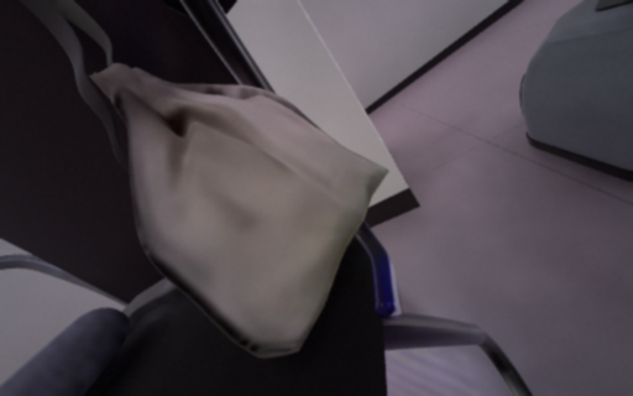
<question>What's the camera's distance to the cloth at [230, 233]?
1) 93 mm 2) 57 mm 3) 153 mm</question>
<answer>2</answer>
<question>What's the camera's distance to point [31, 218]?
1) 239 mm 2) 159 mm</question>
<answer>1</answer>
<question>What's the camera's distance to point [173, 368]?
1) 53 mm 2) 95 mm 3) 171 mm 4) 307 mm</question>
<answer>2</answer>
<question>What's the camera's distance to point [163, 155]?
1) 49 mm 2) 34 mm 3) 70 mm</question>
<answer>3</answer>
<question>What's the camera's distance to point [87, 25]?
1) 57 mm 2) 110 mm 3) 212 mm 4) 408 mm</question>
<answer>2</answer>
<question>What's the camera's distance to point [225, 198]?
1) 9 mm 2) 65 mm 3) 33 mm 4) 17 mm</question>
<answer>2</answer>
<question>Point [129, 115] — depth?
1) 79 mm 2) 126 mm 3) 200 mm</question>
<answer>1</answer>
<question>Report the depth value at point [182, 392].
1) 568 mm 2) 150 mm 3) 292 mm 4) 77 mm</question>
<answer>4</answer>
